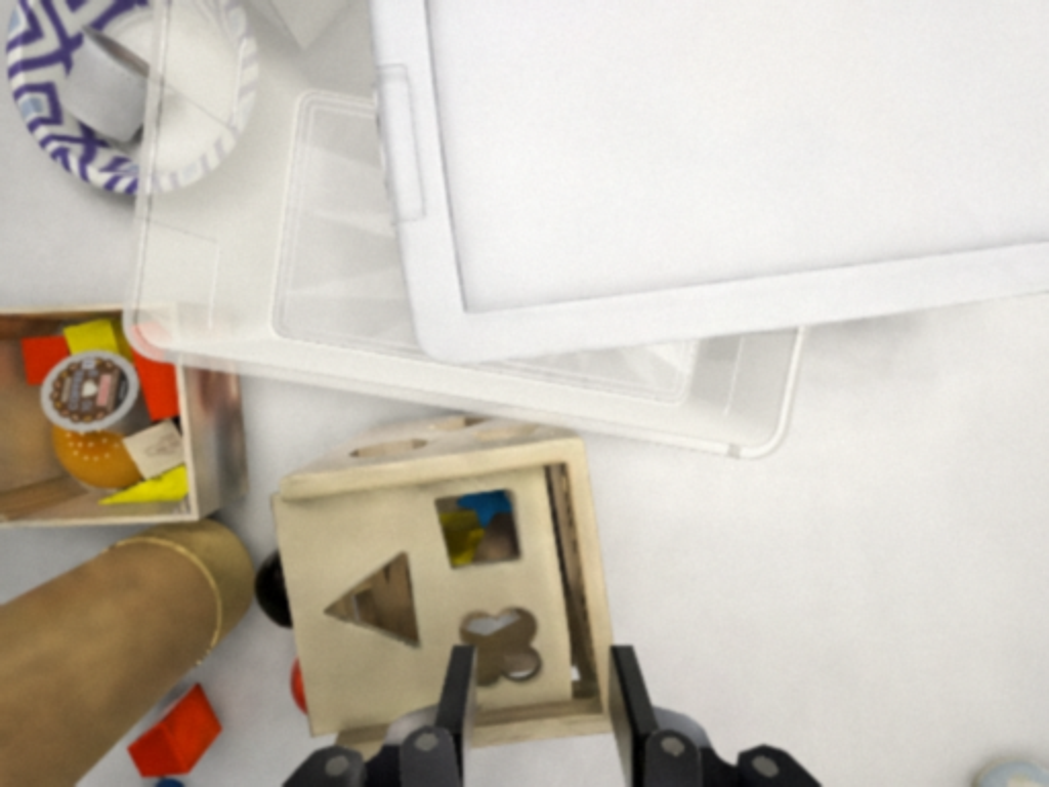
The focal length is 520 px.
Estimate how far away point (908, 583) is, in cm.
38.7
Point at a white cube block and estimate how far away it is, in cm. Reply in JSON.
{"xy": [156, 443], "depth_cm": 33.6}
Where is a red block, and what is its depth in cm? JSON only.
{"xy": [156, 747], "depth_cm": 35.1}
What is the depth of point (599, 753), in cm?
39.8
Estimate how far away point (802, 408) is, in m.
0.374
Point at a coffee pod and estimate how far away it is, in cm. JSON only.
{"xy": [119, 408], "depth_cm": 31.1}
